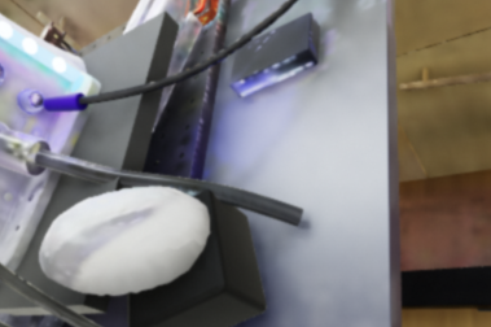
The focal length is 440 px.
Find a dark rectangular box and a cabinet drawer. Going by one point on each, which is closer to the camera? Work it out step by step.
Dark rectangular box: at (271, 60), depth ~ 30.6 cm
Cabinet drawer: at (463, 82), depth ~ 63.6 cm
Depths: 30.6 < 63.6
Closer to the camera: dark rectangular box
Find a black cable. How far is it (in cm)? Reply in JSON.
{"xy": [140, 88], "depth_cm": 27.4}
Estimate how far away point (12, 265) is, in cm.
28.2
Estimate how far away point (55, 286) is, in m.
0.250
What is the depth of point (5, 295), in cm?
27.7
